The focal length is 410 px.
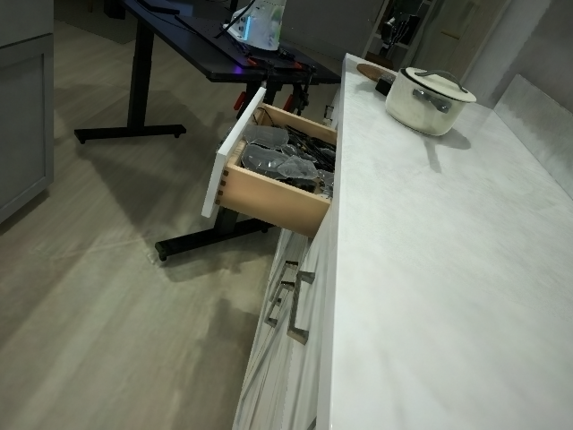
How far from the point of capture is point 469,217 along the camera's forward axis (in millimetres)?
763

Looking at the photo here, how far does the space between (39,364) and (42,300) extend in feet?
0.810

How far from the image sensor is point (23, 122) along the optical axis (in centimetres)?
143.6

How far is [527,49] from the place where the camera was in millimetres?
1562

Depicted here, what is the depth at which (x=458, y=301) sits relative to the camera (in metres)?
0.544

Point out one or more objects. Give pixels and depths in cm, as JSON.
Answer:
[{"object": "cream saucepan lid", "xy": [443, 85], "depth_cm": 107.6}]

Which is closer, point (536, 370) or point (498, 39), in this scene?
point (536, 370)

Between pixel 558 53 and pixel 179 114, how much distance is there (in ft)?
7.292

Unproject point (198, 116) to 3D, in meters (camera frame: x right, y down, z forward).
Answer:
(-0.629, -0.699, 2.894)

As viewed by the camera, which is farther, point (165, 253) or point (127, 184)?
point (127, 184)

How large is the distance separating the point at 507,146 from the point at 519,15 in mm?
849

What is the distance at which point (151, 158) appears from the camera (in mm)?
2294

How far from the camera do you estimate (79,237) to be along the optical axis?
1.667 meters

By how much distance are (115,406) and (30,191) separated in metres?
0.931

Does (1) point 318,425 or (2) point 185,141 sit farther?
(2) point 185,141

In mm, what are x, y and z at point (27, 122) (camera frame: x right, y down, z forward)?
(-930, -332, 1456)

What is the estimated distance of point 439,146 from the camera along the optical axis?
103.8 centimetres

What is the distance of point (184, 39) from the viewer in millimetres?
1334
